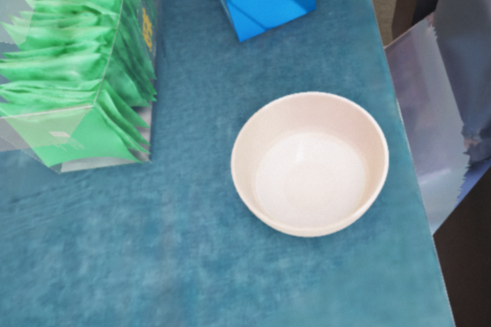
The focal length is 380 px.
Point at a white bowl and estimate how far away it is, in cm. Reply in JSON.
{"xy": [302, 180], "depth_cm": 32.9}
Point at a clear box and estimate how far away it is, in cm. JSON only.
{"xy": [80, 151], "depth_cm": 33.5}
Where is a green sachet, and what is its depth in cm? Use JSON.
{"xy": [13, 97], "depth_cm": 29.5}
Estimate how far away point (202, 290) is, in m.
0.31
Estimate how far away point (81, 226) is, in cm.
34.8
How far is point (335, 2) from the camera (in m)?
0.41
